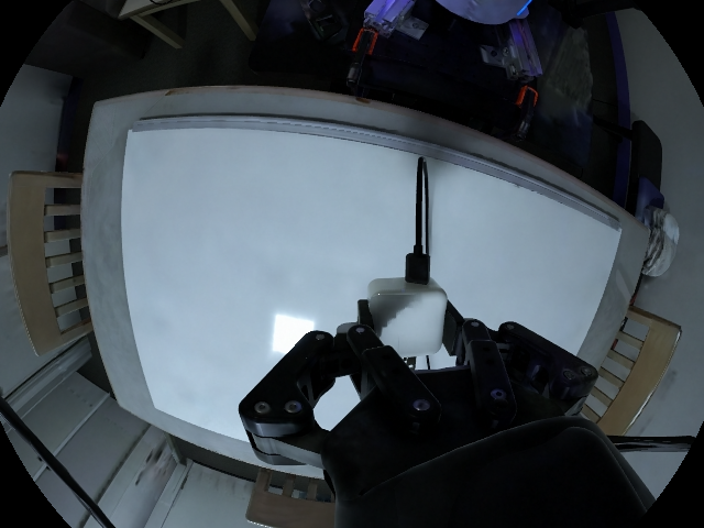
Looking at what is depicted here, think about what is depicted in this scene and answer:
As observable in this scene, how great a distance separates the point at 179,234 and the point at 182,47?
4.378 feet

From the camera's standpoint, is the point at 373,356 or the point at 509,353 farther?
the point at 509,353

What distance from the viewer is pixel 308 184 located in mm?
314

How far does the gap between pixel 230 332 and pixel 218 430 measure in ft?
0.917

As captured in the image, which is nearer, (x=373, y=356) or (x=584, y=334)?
(x=373, y=356)

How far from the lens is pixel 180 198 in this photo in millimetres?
317

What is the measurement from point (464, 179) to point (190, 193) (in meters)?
0.370

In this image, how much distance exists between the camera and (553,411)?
60mm

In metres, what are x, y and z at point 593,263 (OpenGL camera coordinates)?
(0.431, 0.001, -0.336)

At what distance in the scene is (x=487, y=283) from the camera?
34.8 centimetres

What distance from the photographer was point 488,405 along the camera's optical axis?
0.207 ft

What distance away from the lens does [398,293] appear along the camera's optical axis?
14.0 cm

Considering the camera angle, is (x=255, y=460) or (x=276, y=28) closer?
(x=276, y=28)

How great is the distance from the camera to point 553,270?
1.118 ft

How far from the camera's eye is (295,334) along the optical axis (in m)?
0.373

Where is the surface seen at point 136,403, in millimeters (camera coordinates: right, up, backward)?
(-545, -352, -450)

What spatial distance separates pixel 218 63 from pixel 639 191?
76.07 inches
